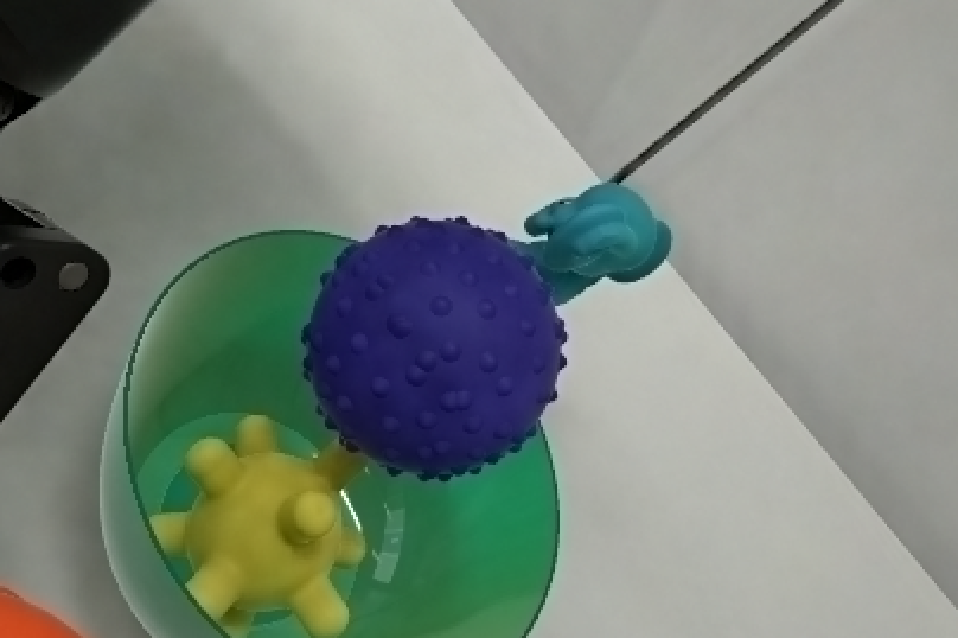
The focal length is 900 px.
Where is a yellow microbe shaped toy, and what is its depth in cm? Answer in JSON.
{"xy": [240, 568], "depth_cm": 26.3}
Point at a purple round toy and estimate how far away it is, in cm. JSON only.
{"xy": [418, 323], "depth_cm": 25.3}
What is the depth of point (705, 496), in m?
0.517
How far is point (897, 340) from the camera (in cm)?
59.6
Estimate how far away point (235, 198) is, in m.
0.404
